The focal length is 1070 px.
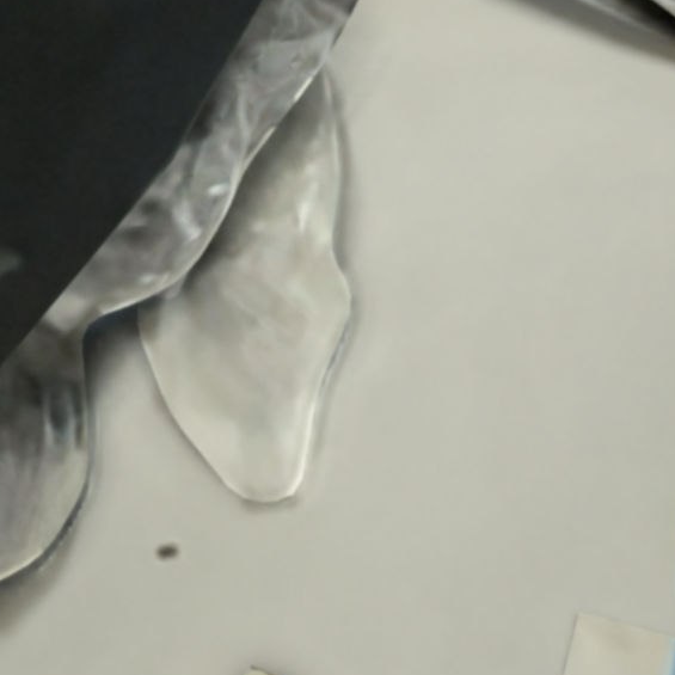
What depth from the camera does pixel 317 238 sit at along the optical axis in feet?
0.607

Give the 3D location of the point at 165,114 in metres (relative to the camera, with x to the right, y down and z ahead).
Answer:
(-0.023, -0.030, 0.141)

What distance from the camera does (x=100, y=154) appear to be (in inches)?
5.25

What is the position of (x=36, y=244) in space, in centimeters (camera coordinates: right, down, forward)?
(-3.8, -1.2, 13.3)

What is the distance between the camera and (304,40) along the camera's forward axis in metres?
0.165

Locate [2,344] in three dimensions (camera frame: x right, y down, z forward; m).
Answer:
(-0.044, 0.001, 0.140)

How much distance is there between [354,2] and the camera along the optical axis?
0.549 feet

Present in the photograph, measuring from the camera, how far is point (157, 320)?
186mm

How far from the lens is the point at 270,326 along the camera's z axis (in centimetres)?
18.3

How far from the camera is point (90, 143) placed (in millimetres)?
130

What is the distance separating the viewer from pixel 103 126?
130 millimetres

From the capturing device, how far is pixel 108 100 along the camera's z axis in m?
0.128
